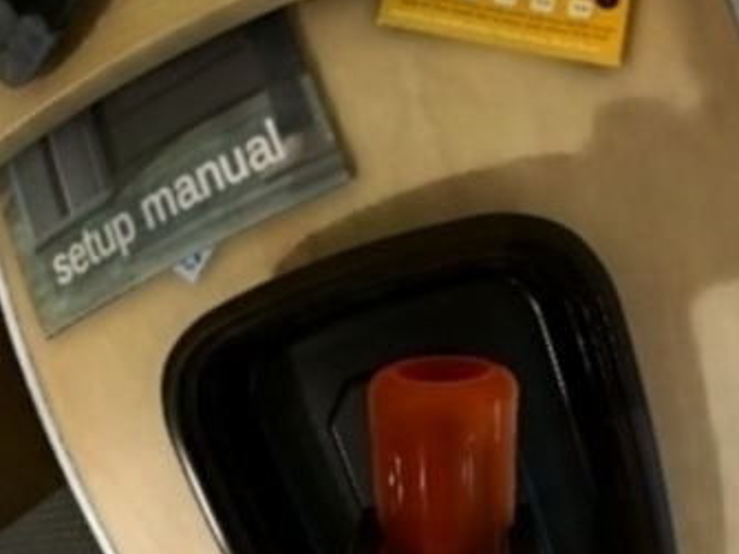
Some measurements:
Along the viewing direction, how far away is the spot at 93,20?
7.0 in
I'd like the distance from the camera to the spot at 340,488.
8.4 in
What's farther from the viewpoint: the spot at 545,67 or the spot at 126,365?
the spot at 126,365
Find the distance between the spot at 276,519 and the spot at 186,314.
3.4 in
What's the depth of the spot at 186,314 in this frame?
8.6 in
